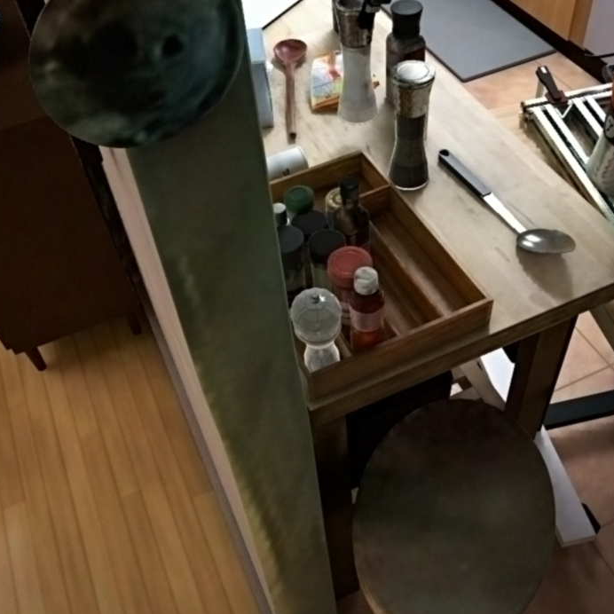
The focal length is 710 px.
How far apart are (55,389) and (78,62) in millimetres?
1777

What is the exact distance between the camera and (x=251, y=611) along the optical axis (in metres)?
1.626

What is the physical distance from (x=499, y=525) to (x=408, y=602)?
182mm

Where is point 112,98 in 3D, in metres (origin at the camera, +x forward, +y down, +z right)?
(0.469, -0.136, -0.128)

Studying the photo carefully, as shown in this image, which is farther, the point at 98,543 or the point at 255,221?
the point at 98,543

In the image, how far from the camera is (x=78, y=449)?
1941mm

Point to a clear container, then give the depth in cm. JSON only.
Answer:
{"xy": [313, 317], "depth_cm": 80.6}

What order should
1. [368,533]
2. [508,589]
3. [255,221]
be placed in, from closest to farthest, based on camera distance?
[255,221] → [508,589] → [368,533]

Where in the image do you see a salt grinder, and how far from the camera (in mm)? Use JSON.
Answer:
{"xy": [366, 108], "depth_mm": 1147}

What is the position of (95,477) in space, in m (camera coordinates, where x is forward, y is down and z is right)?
(1.881, 0.450, -0.558)

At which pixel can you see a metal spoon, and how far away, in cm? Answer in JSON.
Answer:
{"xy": [549, 245], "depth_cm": 101.4}

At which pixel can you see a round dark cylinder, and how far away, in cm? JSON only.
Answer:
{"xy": [472, 574], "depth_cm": 102.4}

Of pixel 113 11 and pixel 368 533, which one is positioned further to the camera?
pixel 368 533

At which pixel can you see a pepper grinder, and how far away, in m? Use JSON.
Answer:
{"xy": [410, 92], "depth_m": 1.003}

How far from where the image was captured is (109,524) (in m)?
1.792

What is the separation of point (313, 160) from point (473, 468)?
571 mm

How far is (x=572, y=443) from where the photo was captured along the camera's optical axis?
6.015 feet

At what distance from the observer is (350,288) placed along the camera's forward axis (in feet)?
2.859

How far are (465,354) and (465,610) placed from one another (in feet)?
1.203

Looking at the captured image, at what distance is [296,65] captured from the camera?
1.398 metres

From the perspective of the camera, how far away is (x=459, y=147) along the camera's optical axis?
1.194 metres

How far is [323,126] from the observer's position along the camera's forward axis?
1.262m
